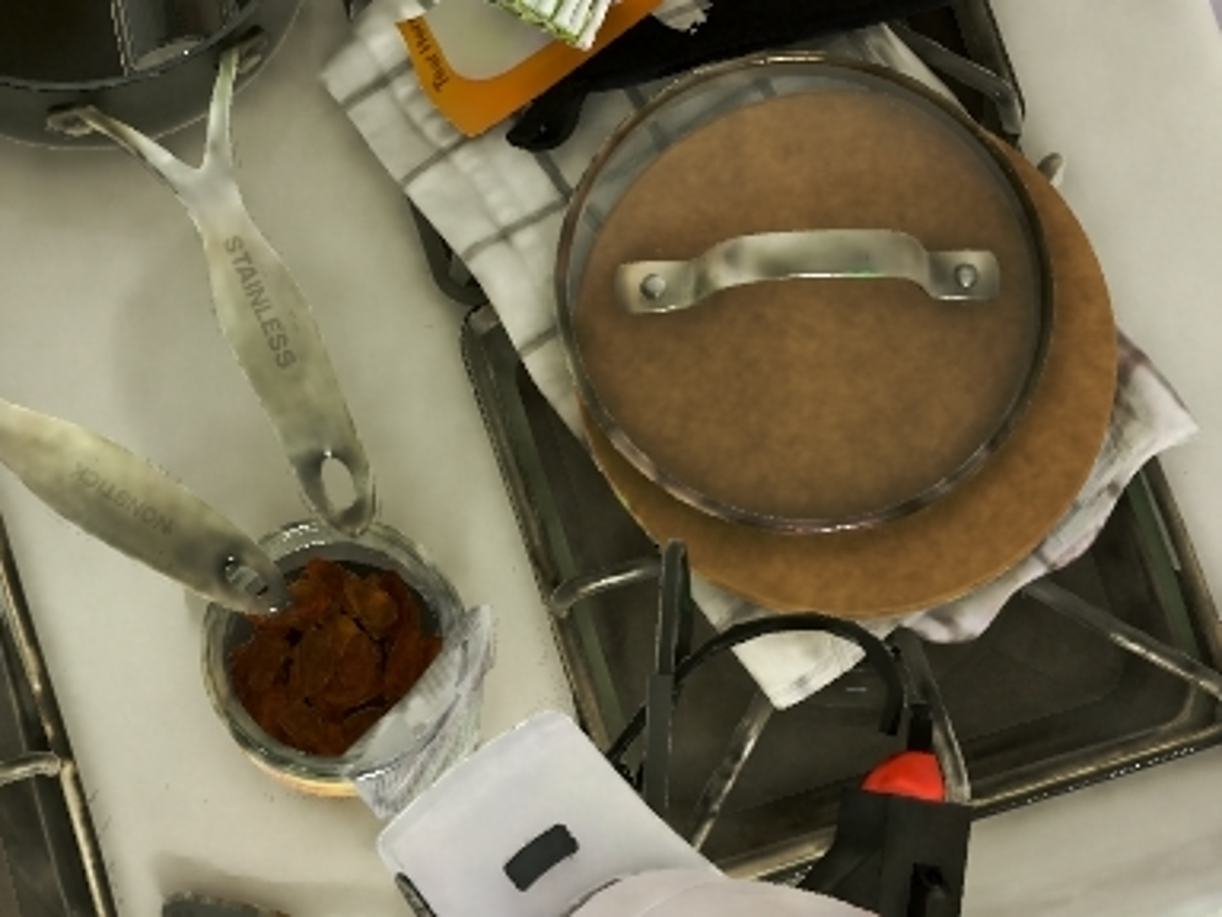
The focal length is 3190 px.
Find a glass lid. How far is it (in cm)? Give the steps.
Position in the image: (781, 297)
Edges: (630, 117), (980, 468)
Size in pixels = √((980 − 630)² + (468 − 117)²) = 496 px
Real size ≈ 16.4 cm
Depth = focal length × real size / size in pixels = 3190 × 16.4 / 496 = 105.5 cm
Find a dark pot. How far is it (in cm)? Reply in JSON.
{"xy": [23, 97], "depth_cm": 104.8}
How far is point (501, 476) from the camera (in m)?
1.101
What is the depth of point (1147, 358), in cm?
106.7
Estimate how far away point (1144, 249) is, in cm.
112.3
